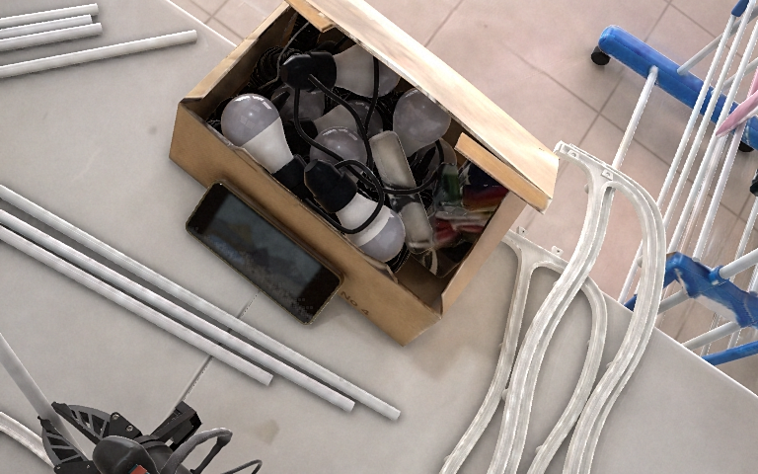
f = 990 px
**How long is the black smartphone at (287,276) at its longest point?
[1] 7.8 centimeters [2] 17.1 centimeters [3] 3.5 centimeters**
[2] 17.1 centimeters

